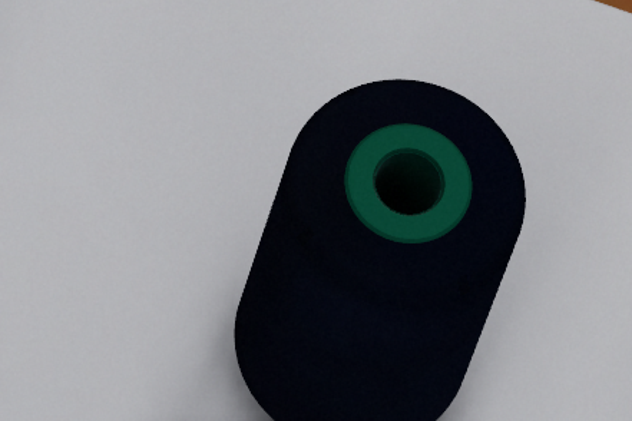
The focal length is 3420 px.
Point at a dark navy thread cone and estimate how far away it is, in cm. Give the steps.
Pixel: (366, 311)
Endpoints: (266, 222), (494, 300)
Span in the image = sqrt((494 - 266)**2 + (300 - 222)**2) = 241 px
True span ~ 5.6 cm
Distance from the camera = focal length * true span / span in the image = 3420 * 5.6 / 241 = 79.5 cm
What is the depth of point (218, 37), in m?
0.913
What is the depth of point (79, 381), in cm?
87.2
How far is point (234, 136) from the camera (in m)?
0.903
